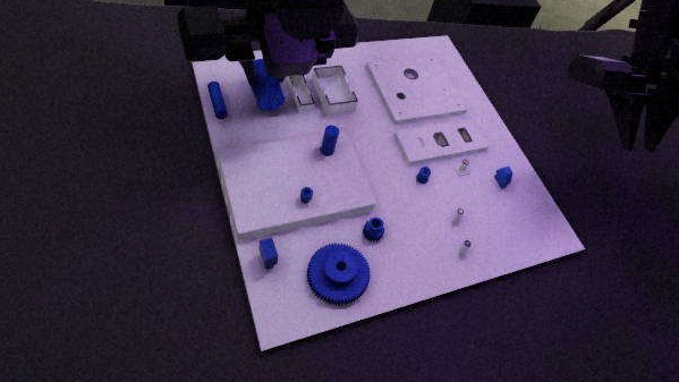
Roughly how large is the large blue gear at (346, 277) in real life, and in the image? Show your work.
Physical span ~ 6.2 cm
Opposite edges: (308, 263), (367, 286)
Apparent span = sqrt((367 - 308)**2 + (286 - 263)**2) = 63 px
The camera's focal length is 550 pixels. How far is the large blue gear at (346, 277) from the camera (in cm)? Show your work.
Depth = focal length * physical span / apparent span = 550 * 6.2 / 63 = 54.1 cm
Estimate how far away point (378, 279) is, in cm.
55.7
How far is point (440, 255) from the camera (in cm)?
59.4
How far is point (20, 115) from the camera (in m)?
0.589
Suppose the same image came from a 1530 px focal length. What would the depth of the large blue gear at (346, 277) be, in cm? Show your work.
Depth = focal length * physical span / apparent span = 1530 * 6.2 / 63 = 150.6 cm
